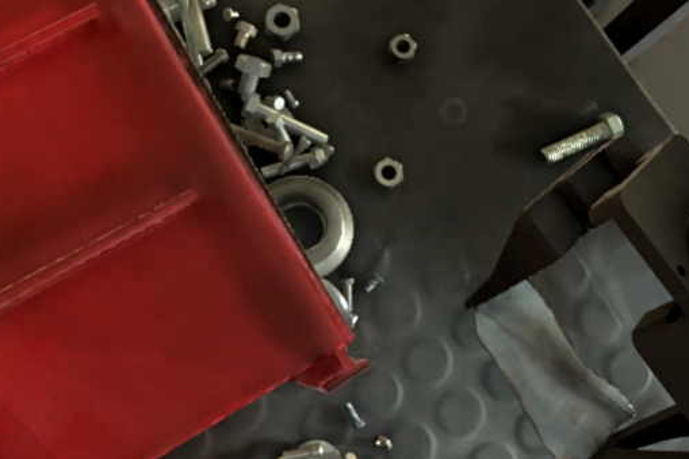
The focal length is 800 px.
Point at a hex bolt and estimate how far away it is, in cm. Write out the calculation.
Location: (554, 152)
Opposite edges: (541, 160), (621, 120)
Apparent size = √((621 - 541)² + (160 - 120)²) = 89 px
Physical size ≈ 4.5 cm
Depth = focal length · physical size / apparent size = 800 · 4.5 / 89 = 40.4 cm
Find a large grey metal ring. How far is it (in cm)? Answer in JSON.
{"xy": [287, 192], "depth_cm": 36.9}
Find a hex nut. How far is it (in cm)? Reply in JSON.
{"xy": [294, 25], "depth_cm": 40.1}
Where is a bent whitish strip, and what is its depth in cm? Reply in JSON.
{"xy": [588, 419], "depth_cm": 33.2}
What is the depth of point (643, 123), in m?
0.427
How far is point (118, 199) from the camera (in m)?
0.248
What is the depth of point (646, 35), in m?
1.114
